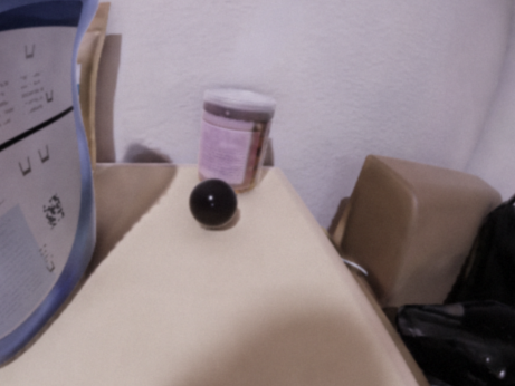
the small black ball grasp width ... 4.6 centimeters
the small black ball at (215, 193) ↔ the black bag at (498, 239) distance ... 52.7 centimeters
